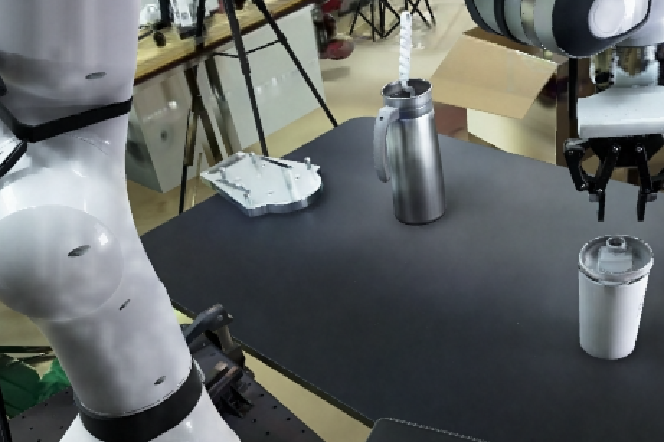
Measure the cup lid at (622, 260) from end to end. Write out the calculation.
Real size ≈ 8.6 cm
Edge pixels: (579, 260), (652, 260)
Size in the image = 652 − 579 = 73 px
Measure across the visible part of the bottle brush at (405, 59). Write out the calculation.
Real size ≈ 12.2 cm
Edge pixels: (404, 11), (407, 92)
Size in the image = √((407 − 404)² + (92 − 11)²) = 81 px
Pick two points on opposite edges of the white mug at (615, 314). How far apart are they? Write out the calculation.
Real size ≈ 7.5 cm
Edge pixels: (579, 312), (640, 316)
Size in the image = √((640 − 579)² + (316 − 312)²) = 61 px
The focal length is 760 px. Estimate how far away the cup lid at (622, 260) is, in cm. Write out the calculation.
Depth = focal length × real size / size in the image = 760 × 8.6 / 73 = 89.5 cm
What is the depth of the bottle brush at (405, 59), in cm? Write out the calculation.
Depth = focal length × real size / size in the image = 760 × 12.2 / 81 = 114.5 cm
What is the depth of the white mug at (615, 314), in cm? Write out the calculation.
Depth = focal length × real size / size in the image = 760 × 7.5 / 61 = 93.4 cm
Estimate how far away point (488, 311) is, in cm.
111.0
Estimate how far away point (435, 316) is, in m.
1.119
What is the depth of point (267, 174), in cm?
151.3
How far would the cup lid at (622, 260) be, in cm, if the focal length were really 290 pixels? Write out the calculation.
Depth = focal length × real size / size in the image = 290 × 8.6 / 73 = 34.2 cm
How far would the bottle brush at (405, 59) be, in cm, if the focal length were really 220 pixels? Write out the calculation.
Depth = focal length × real size / size in the image = 220 × 12.2 / 81 = 33.1 cm
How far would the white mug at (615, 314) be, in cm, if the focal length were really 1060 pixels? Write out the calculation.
Depth = focal length × real size / size in the image = 1060 × 7.5 / 61 = 130.3 cm
